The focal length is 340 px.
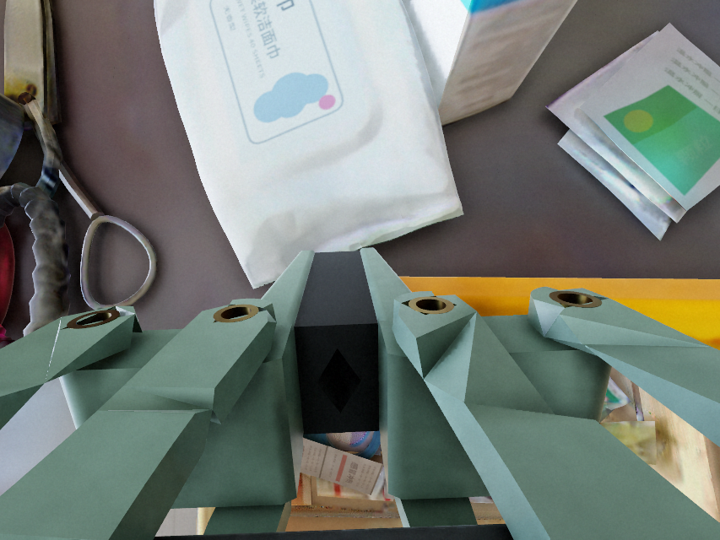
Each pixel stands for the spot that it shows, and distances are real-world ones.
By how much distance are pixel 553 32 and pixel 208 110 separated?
0.438 feet

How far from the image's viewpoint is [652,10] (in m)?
0.17

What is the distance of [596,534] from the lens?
0.059 feet

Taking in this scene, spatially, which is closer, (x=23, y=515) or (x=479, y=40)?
(x=23, y=515)

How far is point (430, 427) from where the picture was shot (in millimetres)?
46

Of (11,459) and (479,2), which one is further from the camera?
(11,459)

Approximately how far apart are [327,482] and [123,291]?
375 mm

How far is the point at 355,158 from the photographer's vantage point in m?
0.13

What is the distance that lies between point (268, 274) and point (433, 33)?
11.0 cm

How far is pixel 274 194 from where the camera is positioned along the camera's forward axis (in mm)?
128

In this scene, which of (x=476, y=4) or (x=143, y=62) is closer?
(x=476, y=4)

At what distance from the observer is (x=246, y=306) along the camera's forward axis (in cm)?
4.7

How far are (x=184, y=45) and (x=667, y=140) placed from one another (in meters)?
0.20

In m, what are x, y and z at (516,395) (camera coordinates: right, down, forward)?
(0.014, 0.011, 0.031)

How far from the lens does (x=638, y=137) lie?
145 mm

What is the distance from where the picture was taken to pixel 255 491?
0.05m

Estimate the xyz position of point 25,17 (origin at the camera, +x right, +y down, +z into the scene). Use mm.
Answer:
(-189, -143, 179)
